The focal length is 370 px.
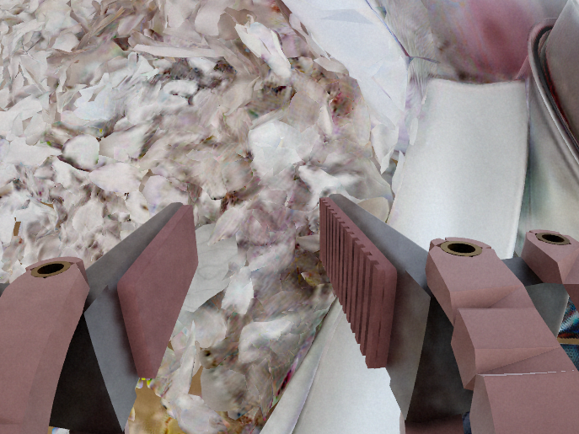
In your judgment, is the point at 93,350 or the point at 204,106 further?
the point at 204,106

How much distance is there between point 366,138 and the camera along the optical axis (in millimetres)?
148

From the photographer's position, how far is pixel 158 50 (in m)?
0.136

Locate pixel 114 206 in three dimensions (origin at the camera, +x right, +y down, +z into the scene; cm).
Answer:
(-8.2, -0.5, 15.8)

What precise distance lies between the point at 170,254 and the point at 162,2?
0.125 meters

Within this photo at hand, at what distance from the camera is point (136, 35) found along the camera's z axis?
0.140 metres

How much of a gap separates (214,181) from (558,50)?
0.155 m

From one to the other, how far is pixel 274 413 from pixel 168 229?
0.295ft

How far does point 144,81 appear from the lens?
0.507 feet

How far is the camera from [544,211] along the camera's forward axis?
133 mm

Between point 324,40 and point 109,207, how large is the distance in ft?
0.400

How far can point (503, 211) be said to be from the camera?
135 millimetres

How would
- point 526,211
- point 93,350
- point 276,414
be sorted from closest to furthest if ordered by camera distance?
point 93,350
point 276,414
point 526,211

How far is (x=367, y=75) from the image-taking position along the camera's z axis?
12.9cm

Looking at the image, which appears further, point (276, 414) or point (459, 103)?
point (459, 103)

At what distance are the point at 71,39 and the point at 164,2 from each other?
0.053 m

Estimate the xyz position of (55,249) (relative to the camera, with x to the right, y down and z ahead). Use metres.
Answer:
(-0.125, 0.017, 0.168)

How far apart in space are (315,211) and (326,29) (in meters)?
0.075

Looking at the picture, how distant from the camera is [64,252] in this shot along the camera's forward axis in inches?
6.63

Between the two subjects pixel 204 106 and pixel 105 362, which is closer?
pixel 105 362

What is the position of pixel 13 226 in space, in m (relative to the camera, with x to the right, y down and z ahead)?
(-0.155, 0.005, 0.166)

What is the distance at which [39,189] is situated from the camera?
17.0 cm

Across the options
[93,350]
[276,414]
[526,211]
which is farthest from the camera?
[526,211]
